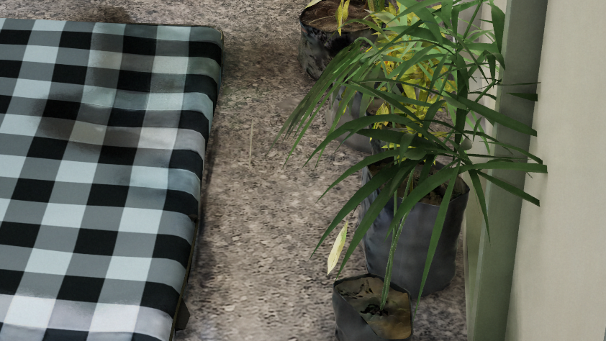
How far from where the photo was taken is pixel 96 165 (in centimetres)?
210.5

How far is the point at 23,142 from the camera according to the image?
2147mm

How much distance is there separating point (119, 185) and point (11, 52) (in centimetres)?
39.4

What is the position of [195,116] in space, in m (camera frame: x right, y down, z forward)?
(-0.148, -0.074, 2.218)

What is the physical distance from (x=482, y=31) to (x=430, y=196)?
11.00 inches

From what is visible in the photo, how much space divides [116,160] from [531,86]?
69.4 cm

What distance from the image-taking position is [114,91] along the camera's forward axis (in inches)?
89.61

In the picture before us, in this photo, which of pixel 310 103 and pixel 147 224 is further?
pixel 147 224

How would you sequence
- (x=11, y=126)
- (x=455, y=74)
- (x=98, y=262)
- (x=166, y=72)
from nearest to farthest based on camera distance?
(x=455, y=74) → (x=98, y=262) → (x=11, y=126) → (x=166, y=72)

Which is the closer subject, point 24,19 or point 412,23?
point 412,23

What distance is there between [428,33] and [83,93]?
2.316 ft

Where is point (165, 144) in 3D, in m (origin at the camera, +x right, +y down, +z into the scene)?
(-0.184, -0.034, 2.156)

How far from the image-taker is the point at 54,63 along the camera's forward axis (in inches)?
91.66

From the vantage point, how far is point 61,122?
2196 mm

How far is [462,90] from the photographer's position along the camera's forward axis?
5.400 ft

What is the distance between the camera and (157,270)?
1914 mm

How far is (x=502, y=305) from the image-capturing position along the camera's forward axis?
5.777 feet

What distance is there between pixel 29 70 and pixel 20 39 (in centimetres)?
9.4

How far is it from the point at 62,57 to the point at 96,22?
0.127 metres

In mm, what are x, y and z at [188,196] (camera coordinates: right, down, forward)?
(-146, 34, 2055)

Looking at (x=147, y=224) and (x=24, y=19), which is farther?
(x=24, y=19)

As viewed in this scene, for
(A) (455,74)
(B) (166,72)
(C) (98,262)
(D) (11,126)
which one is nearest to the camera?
(A) (455,74)

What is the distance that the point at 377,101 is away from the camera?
2164mm
